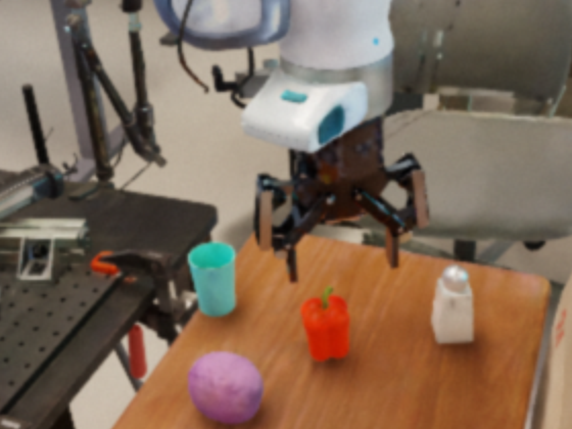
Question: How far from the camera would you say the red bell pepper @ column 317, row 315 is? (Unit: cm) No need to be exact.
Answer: About 79cm.

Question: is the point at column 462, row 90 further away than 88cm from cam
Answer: Yes.

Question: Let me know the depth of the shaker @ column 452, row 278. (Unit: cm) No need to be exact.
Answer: About 80cm.

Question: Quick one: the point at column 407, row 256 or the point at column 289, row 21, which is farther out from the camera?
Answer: The point at column 407, row 256.

